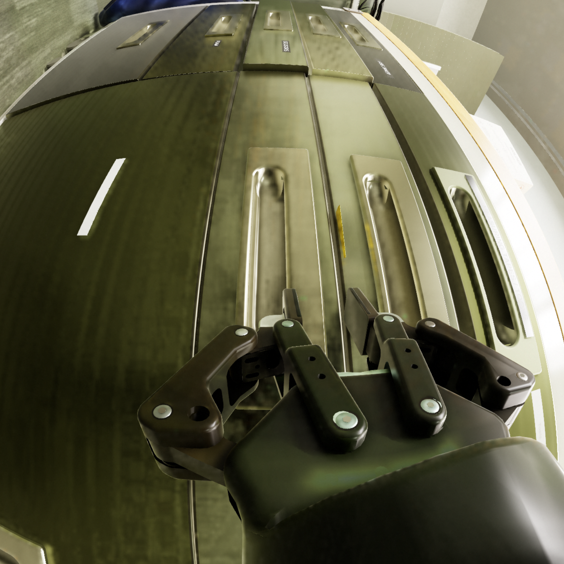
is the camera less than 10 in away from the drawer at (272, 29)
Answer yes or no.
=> No.
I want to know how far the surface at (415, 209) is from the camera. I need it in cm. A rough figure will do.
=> 22 cm.
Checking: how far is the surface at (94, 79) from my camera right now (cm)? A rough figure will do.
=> 32 cm.
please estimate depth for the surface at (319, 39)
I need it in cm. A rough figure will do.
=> 39 cm.
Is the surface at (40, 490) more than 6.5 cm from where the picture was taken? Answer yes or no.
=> Yes.
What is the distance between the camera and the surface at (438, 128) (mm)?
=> 291 mm.
